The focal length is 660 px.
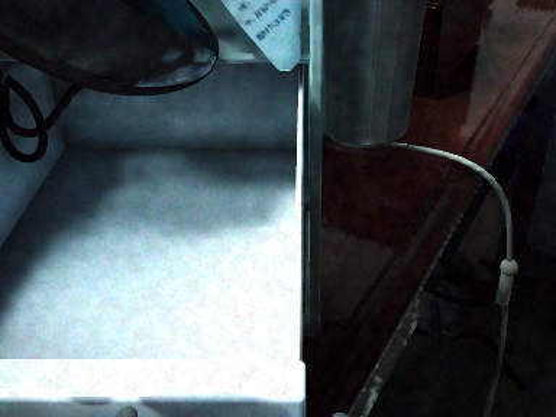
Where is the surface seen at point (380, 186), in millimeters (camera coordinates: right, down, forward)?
(62, -14, 402)

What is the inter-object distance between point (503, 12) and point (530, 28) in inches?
2.14

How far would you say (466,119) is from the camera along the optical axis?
0.477 m

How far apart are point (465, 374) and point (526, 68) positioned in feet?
2.820

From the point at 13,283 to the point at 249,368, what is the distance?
5.32 inches

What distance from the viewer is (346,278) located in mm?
329

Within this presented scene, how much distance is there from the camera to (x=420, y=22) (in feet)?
0.797

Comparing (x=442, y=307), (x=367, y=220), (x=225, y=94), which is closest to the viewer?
(x=225, y=94)

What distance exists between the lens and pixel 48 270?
22.8cm

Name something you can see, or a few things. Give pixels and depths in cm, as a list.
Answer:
- white hanging cable [511,268]: 43.3 cm
- black pouch [89,41]: 20.6 cm

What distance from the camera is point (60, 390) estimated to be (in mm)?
113

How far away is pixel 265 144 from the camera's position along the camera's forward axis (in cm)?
29.7

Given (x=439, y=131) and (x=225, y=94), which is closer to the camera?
(x=225, y=94)

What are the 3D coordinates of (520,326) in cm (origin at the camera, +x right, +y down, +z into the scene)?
(51.4, 25.0, 138.4)

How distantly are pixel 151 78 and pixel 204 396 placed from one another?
0.122m

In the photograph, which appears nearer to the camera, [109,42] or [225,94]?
[109,42]

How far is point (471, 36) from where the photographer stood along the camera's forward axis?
575mm

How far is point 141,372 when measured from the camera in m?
0.116
